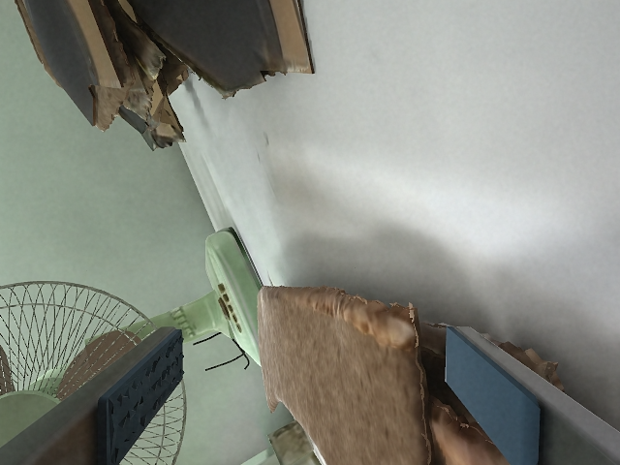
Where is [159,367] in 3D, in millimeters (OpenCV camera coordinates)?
(-45, 41, 119)

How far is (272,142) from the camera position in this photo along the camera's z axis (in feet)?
0.973

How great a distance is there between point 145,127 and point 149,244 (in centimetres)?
62.5

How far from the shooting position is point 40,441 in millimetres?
72

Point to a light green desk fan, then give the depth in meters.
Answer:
(229, 274), 0.637 meters

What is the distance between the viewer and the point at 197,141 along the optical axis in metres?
0.665

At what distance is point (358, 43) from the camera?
15.2 centimetres

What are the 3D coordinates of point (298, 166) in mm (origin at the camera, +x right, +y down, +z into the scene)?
(-7, -45, 265)

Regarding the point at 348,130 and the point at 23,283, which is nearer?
the point at 348,130

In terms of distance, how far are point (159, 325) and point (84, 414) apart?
726 mm

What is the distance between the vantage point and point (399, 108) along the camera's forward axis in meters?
0.145

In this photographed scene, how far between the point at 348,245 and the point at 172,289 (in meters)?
0.830

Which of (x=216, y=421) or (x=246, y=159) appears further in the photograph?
(x=216, y=421)

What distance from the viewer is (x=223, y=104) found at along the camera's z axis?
39.0 centimetres

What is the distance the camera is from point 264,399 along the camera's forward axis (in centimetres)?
105.1

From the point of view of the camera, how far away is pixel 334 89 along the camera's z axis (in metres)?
0.182

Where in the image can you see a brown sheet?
[320,362]

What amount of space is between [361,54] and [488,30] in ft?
0.200

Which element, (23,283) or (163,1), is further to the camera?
(23,283)
